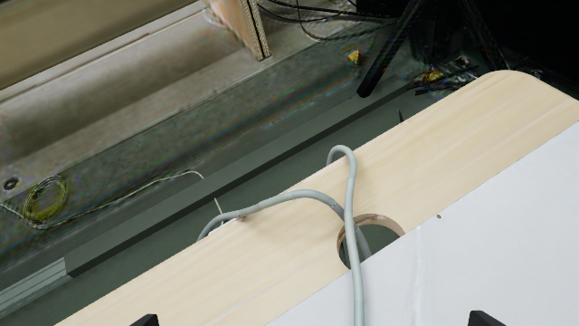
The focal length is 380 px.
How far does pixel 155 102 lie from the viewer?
1592mm

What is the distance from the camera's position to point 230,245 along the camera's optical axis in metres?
0.34

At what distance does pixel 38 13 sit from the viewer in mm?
1193

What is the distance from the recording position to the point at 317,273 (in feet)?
1.02

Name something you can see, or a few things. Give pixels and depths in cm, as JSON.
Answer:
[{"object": "grey cable", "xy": [256, 209], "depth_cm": 32.8}]

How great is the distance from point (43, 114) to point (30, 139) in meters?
0.16

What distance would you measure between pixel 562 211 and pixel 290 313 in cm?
21.0

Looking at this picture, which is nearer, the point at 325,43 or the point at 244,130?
the point at 244,130

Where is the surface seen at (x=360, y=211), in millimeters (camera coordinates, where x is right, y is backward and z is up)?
(64, -339, -43)

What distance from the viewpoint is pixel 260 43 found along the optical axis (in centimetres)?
158.8

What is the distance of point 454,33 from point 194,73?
1.05 meters

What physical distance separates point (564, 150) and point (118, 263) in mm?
1139

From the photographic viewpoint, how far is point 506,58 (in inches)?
52.72

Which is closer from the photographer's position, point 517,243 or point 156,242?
point 517,243

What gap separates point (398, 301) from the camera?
0.848 ft

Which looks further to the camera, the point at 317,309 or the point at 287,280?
the point at 287,280

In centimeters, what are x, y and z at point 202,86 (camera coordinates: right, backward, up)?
(-36.9, -159.8, 32.3)

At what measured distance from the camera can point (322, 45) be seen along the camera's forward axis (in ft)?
5.28
